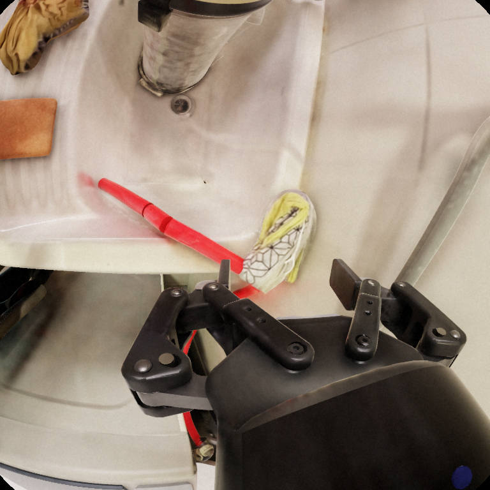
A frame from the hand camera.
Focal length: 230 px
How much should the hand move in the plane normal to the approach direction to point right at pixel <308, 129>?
right by 59mm, up by 123mm

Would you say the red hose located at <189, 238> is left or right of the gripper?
left

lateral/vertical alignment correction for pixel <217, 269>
left by 59mm, down by 56mm

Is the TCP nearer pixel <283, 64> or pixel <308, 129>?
pixel <308, 129>

